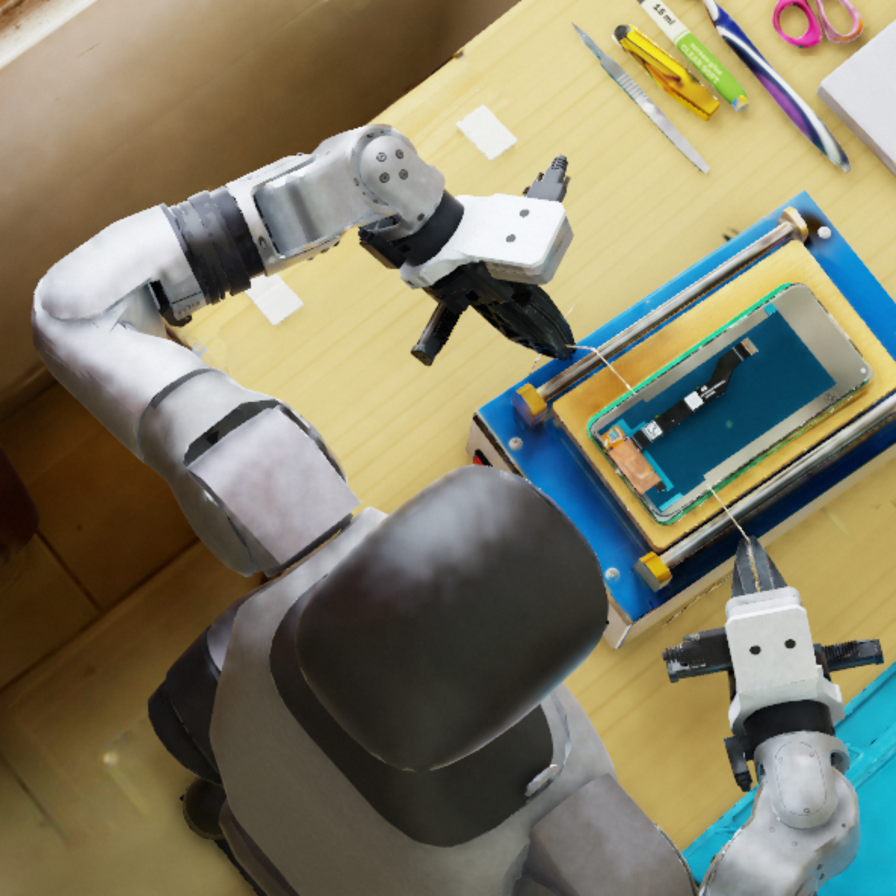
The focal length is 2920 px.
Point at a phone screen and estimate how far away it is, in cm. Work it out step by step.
Pixel: (787, 340)
Edge pixels: (621, 478), (841, 326)
Apparent size = √((841 - 621)² + (478 - 326)²) = 267 px
True size ≈ 16.7 cm
Depth = focal length × true size / apparent size = 2920 × 16.7 / 267 = 182.6 cm
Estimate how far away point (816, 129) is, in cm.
192.7
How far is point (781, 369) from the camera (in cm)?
177.2
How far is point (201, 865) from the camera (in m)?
2.545
